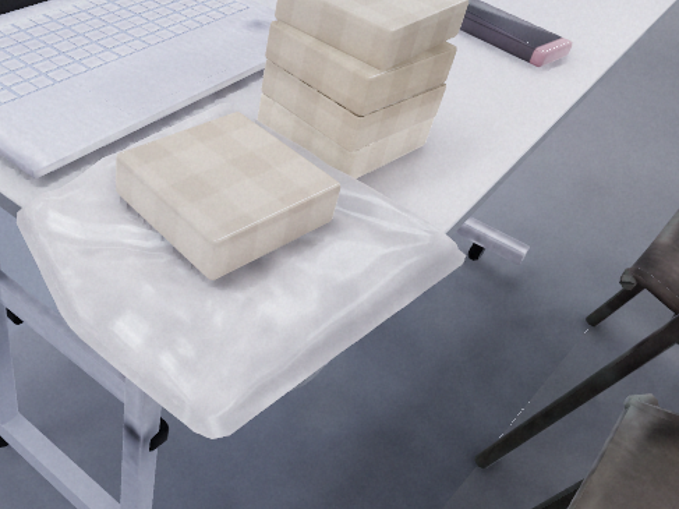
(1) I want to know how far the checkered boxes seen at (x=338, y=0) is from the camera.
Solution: 49.0 centimetres
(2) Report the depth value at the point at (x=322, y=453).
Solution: 117.0 centimetres
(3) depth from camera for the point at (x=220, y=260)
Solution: 38.9 centimetres
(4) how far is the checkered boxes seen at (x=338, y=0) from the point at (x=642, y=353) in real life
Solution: 66.7 centimetres
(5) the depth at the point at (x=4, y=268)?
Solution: 129.3 centimetres
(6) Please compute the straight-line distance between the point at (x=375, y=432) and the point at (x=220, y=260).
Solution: 89.4 centimetres
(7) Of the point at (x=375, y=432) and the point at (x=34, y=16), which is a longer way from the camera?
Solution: the point at (x=375, y=432)
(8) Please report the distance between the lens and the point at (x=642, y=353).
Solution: 96.7 centimetres
